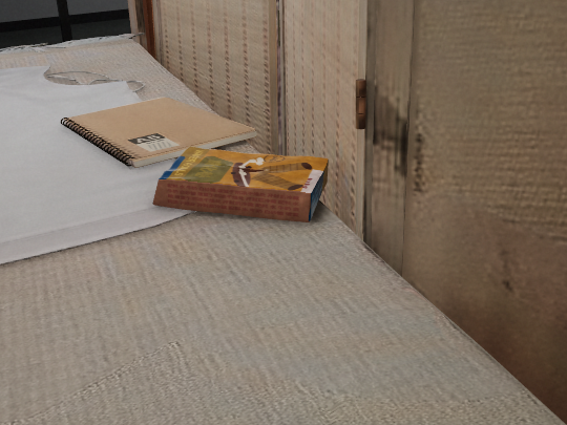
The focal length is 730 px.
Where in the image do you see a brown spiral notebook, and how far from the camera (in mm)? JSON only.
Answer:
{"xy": [163, 122], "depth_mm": 879}

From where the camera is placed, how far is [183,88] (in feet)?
3.50

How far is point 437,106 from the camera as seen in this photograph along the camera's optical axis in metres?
0.56

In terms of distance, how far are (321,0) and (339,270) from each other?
1.012ft

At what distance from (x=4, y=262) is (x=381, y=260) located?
0.30 m

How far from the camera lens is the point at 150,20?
57.04 inches

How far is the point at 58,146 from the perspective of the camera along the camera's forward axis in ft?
2.75

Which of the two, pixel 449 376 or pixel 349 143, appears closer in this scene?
pixel 449 376

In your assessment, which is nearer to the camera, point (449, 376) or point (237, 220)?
point (449, 376)

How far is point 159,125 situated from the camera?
868 mm

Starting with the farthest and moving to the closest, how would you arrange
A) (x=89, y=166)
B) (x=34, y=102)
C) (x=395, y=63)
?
1. (x=34, y=102)
2. (x=89, y=166)
3. (x=395, y=63)

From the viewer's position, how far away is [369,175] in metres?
0.60

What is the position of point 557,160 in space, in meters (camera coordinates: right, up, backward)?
(0.200, 0.038, -0.537)

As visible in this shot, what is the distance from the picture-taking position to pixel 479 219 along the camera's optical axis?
0.58 meters

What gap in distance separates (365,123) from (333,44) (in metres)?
0.15

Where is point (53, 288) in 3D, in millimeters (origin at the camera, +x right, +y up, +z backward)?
(-172, -57, -541)

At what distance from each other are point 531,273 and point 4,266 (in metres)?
0.42

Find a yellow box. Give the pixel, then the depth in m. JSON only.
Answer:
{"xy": [192, 175], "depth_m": 0.660}

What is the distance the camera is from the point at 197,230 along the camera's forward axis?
0.62m
